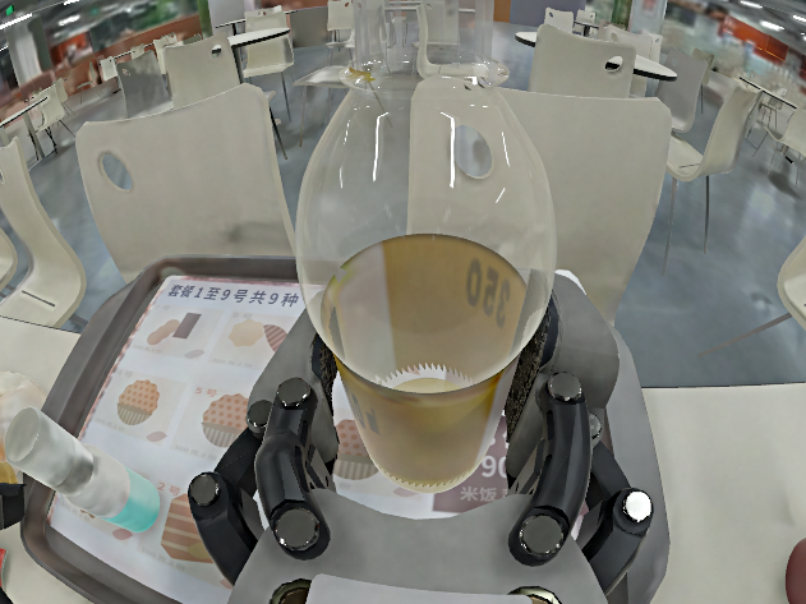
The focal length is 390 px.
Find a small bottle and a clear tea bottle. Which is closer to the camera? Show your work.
Small bottle: pixel (118, 485), depth ≈ 14.5 cm
Clear tea bottle: pixel (387, 185), depth ≈ 5.7 cm
Compare the depths: 5.7 < 14.5
Closer: clear tea bottle
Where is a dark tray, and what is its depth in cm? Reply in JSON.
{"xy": [70, 393], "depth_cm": 20.9}
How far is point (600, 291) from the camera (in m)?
0.596
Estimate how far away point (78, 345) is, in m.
0.240
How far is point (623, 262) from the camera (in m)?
0.542
